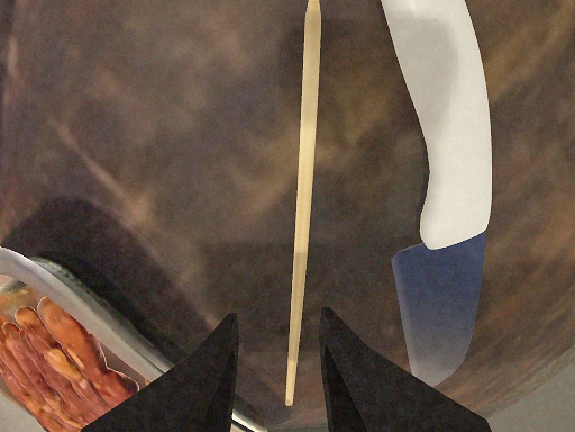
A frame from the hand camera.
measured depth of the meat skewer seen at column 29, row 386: 14cm
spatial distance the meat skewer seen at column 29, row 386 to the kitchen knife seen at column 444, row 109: 31cm
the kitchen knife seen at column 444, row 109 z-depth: 7cm
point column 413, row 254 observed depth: 10cm
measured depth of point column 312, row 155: 8cm
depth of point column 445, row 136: 7cm
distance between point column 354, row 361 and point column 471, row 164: 6cm
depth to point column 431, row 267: 10cm
